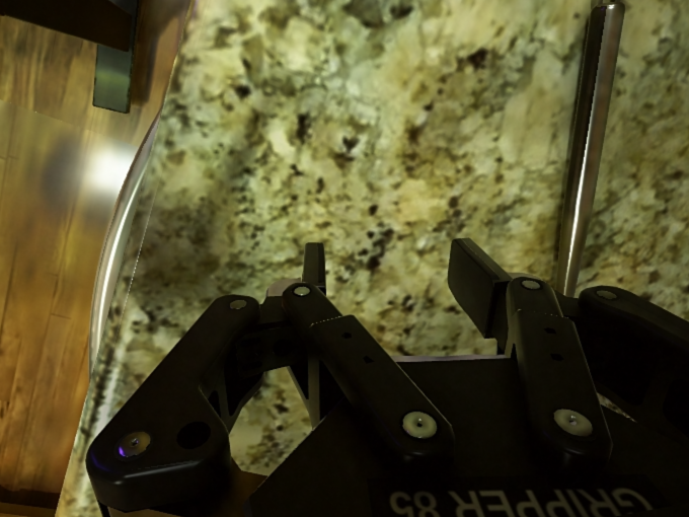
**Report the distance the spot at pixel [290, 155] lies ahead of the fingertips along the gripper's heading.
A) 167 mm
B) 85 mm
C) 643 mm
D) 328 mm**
B

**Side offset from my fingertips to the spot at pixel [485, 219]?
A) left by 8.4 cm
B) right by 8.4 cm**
B

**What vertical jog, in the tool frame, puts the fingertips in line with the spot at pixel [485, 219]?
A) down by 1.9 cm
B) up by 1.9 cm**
A

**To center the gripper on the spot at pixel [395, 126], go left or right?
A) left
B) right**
B

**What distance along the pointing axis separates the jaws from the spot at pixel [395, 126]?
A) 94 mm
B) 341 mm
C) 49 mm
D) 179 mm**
A

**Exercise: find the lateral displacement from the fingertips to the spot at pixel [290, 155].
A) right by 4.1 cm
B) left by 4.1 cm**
B

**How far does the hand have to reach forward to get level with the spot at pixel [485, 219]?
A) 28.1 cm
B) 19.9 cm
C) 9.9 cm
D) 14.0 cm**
C

